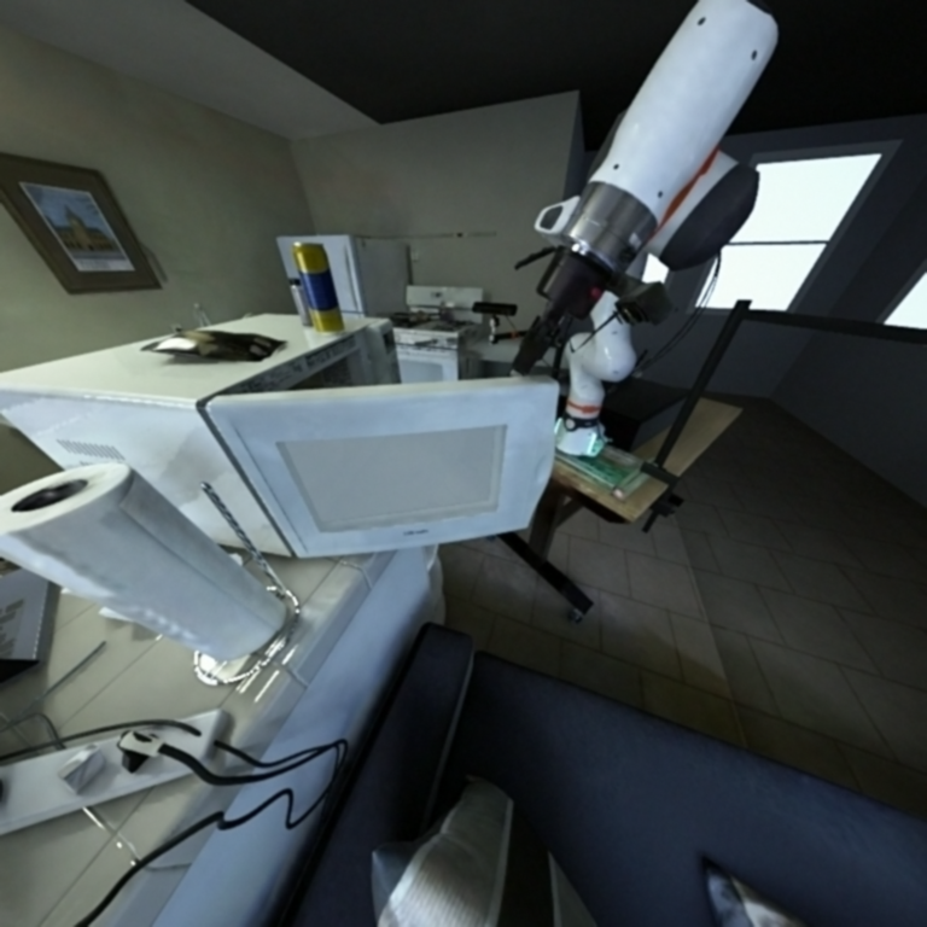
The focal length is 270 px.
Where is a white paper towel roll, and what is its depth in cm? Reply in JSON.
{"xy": [100, 543], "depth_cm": 22.1}
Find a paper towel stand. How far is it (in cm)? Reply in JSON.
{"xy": [248, 542], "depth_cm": 35.7}
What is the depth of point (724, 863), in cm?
52.0
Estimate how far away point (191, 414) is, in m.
0.315
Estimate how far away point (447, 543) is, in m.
1.626
